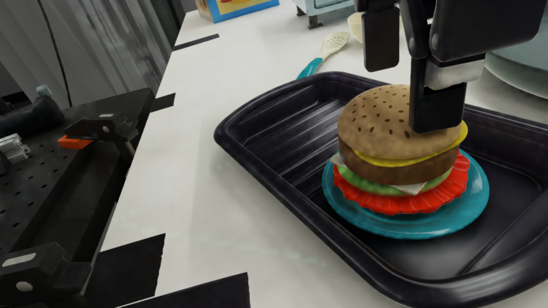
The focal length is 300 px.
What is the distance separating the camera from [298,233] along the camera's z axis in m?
0.195

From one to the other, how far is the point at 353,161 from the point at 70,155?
31.3 cm

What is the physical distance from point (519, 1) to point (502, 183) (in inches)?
5.53

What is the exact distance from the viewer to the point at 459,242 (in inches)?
6.40

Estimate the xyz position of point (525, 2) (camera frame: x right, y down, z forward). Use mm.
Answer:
(70, -42, 84)

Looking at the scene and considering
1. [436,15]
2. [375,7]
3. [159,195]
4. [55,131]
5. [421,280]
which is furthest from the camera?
[55,131]

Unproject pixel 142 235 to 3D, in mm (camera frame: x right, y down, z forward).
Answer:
(-98, 61, 226)

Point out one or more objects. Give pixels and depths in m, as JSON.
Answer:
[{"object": "toy hamburger", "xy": [389, 183], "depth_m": 0.162}, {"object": "spatula", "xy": [331, 48], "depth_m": 0.456}]

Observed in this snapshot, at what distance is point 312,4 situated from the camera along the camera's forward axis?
528 millimetres

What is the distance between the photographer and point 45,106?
428 millimetres

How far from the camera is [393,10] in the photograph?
183 mm

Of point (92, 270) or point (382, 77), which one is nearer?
point (92, 270)

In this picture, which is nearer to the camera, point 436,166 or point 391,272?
point 391,272

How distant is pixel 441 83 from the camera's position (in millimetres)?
113

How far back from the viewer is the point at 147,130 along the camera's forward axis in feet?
1.223

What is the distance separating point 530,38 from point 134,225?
0.254 metres

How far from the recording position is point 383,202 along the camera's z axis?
0.169m

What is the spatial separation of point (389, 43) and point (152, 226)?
0.214 metres
